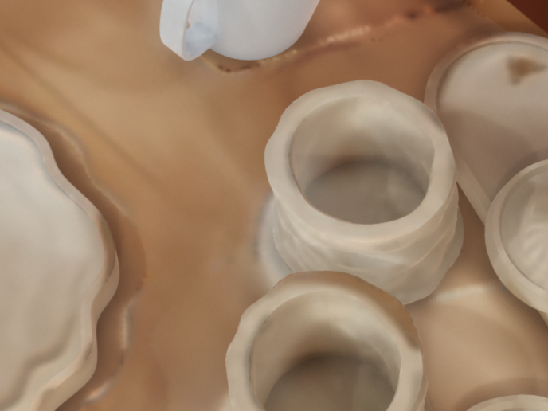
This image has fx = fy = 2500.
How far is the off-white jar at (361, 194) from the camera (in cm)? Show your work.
Physical span ≈ 7.7 cm
Edges: (274, 205), (456, 183)
Apparent span = √((456 − 274)² + (205 − 183)²) = 183 px
Distance = focal length × physical span ÷ apparent span = 2500 × 7.7 ÷ 183 = 105.2 cm
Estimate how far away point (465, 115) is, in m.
1.113
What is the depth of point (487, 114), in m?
1.113
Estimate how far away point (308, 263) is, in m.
1.063
